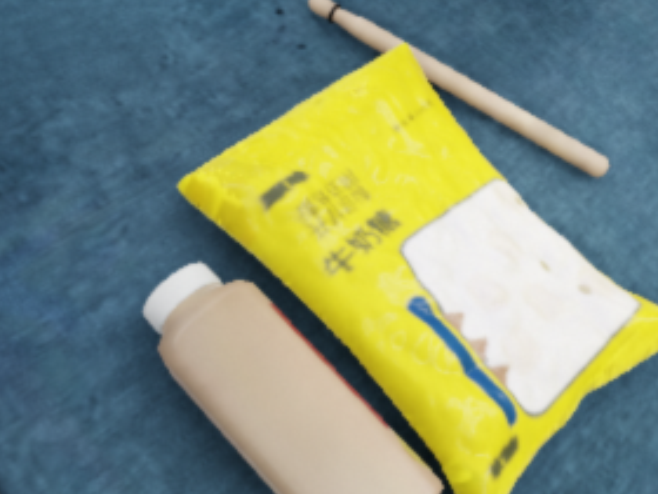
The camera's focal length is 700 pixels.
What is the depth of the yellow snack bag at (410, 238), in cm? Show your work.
Real size ~ 22.3 cm
Opposite edges: (290, 110), (573, 413)
Size in the image = sqrt((573 - 290)**2 + (413 - 110)**2) = 415 px
Depth = focal length * real size / size in the image = 700 * 22.3 / 415 = 37.6 cm
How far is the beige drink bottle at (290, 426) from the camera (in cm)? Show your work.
Real size ~ 5.5 cm
Opposite edges: (249, 465), (342, 378)
Size in the image = sqrt((342 - 249)**2 + (465 - 378)**2) = 127 px
Depth = focal length * real size / size in the image = 700 * 5.5 / 127 = 30.3 cm
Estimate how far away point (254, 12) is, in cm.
48.5
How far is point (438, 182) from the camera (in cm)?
40.0
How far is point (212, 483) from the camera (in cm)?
34.4
